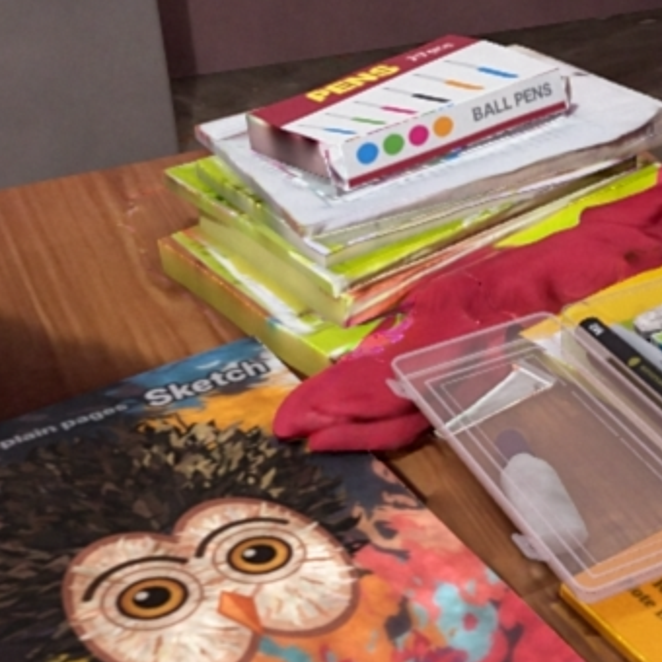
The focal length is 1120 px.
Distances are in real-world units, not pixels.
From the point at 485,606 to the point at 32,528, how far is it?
0.19 m

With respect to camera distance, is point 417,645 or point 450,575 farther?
point 450,575

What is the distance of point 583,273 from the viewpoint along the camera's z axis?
1.919 ft

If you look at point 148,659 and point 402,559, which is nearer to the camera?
point 148,659

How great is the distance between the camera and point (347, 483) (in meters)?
0.47

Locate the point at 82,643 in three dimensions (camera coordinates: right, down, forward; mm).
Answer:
(-92, 116, 408)

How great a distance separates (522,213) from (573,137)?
0.179ft

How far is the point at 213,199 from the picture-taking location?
24.55 inches

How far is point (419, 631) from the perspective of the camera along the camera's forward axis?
15.83 inches

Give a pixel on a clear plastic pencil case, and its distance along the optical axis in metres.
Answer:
[522,392], 0.483 metres

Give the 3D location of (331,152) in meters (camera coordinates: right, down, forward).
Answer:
(0.000, -0.088, 0.566)

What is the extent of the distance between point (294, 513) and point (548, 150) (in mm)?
259

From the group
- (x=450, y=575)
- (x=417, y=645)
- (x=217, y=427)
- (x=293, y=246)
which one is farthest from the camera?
(x=293, y=246)

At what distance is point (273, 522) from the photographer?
18.01 inches

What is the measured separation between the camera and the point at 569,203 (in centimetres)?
61.3

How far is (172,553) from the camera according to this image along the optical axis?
446mm

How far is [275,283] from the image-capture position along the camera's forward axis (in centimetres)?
59.7

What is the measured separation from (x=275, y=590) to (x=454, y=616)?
6.9 cm
